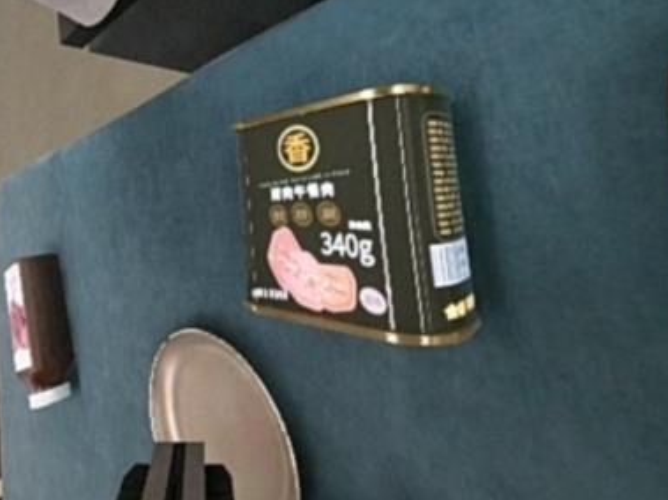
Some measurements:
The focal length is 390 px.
Estimate how far from the lens the juice bottle @ (48, 360) is.
Answer:
~0.370 meters
What is the distance between the camera and the can @ (344, 247)?
Answer:
~0.163 meters
The can @ (344, 247) and the juice bottle @ (48, 360): distance?
Answer:
~0.390 meters
I'd like the distance from the camera to the spot at pixel (226, 4).
Answer:
~0.320 meters
Tell me which of the spot at pixel (265, 433) and the spot at pixel (168, 449) sits nearer to the lens.
Answer:
The spot at pixel (168, 449)
